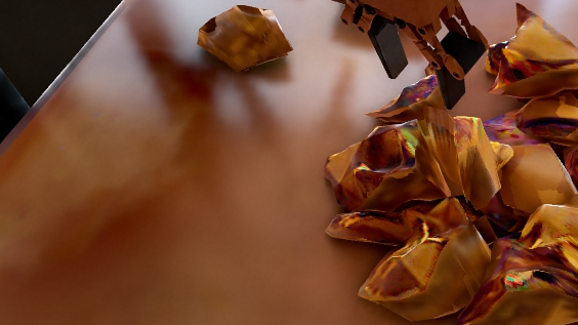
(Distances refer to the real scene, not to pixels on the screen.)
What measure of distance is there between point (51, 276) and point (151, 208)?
0.09 m

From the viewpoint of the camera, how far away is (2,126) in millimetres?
648

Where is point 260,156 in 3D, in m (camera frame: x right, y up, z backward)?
(-0.025, 0.005, -0.436)

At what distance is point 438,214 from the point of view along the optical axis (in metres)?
0.34

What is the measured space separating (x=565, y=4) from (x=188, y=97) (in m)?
0.41

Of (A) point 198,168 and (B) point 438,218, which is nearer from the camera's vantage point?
(B) point 438,218

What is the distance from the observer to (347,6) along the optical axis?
386 mm

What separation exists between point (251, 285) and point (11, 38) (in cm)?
140.1

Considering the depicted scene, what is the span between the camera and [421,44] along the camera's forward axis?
1.135 ft

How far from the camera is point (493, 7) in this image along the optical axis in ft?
1.75

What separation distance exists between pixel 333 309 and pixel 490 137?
0.611ft

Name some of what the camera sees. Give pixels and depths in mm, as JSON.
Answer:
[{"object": "crumpled gold foil", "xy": [250, 31], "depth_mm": 506}]

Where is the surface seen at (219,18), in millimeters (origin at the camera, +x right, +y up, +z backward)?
(-70, 147, -517)

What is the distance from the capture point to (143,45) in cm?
56.4

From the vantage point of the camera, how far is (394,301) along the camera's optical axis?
30.8 centimetres

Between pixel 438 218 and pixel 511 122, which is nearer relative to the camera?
pixel 438 218

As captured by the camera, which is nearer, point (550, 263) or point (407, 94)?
point (550, 263)

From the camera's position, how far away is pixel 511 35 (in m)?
0.50
